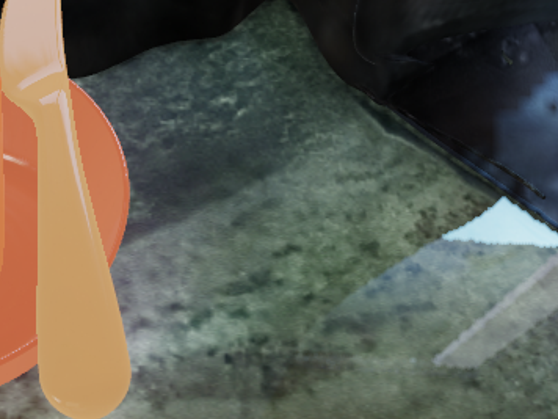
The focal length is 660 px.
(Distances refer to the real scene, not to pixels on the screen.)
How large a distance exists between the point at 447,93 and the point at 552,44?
0.211ft

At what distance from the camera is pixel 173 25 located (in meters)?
0.29

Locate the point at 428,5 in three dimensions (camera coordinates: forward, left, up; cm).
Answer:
(27.6, -5.6, 7.9)

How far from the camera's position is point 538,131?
30.3cm

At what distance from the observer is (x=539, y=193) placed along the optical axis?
0.930 feet

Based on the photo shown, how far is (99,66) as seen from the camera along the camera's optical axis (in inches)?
10.78

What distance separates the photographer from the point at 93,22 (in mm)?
265

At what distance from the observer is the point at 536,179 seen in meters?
0.29

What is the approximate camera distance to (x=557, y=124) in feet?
1.01

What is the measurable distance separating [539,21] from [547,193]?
0.08 meters

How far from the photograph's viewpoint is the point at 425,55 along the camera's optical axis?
0.29 metres

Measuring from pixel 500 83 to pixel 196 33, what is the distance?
13.2cm

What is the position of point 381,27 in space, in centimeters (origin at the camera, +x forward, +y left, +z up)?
(27.6, -3.8, 7.1)

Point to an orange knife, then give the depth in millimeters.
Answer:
[90,349], 150 millimeters
